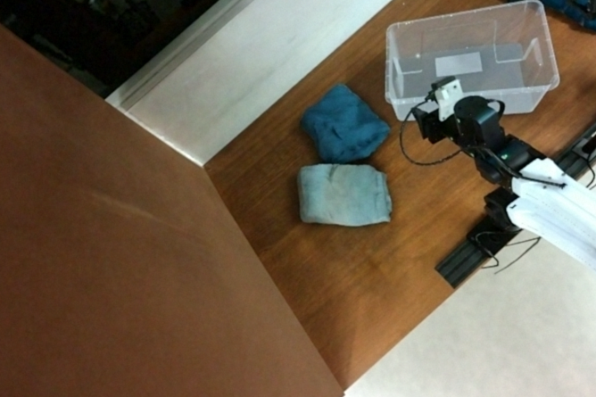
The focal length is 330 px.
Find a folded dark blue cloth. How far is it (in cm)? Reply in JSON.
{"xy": [342, 137], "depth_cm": 94.6}
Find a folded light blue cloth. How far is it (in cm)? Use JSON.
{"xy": [321, 204], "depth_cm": 89.1}
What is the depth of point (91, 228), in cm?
41.9
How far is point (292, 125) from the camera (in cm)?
110.8
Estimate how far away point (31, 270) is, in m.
0.299
